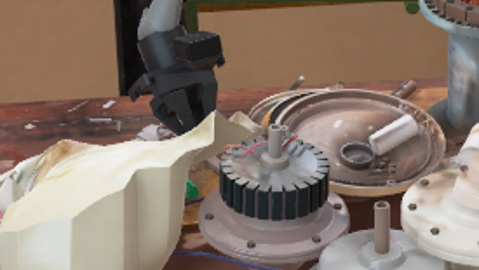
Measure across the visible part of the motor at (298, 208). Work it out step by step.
Real size ≈ 14.5 cm
Endpoints: (219, 175), (348, 229)
Size in the image = √((348 - 219)² + (229 - 175)²) = 140 px
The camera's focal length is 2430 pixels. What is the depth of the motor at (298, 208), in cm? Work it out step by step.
Distance from the camera = focal length × real size / size in the image = 2430 × 14.5 / 140 = 251.7 cm
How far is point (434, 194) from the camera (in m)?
2.472
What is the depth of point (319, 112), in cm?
267.9
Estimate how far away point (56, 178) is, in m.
2.457
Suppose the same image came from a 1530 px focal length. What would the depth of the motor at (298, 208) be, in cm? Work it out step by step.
Distance from the camera = focal length × real size / size in the image = 1530 × 14.5 / 140 = 158.5 cm
